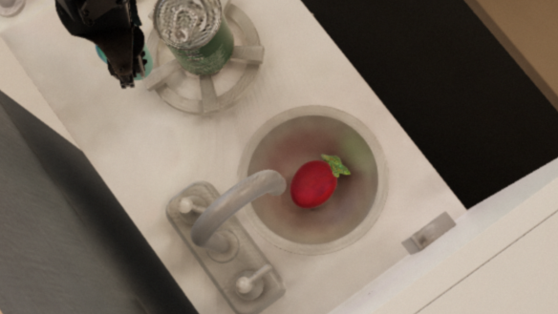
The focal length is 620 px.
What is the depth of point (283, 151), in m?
0.71
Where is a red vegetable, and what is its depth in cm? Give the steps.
Position in the image: (322, 178)
Edges: (294, 203), (339, 158)
Size in pixels = sqrt((339 - 294)^2 + (203 - 158)^2) = 64 px
True size ≈ 7.3 cm
Distance = focal length * true size / size in pixels = 620 * 7.3 / 64 = 70.7 cm
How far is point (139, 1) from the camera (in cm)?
70.3
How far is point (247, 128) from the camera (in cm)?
67.7
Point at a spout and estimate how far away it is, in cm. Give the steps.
Position in the image: (254, 184)
Edges: (200, 247), (273, 170)
Size in pixels = sqrt((273 - 200)^2 + (247 - 170)^2) = 106 px
True size ≈ 9.2 cm
Distance = focal length * true size / size in pixels = 620 * 9.2 / 106 = 53.8 cm
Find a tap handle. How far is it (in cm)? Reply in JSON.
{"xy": [254, 286], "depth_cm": 62.1}
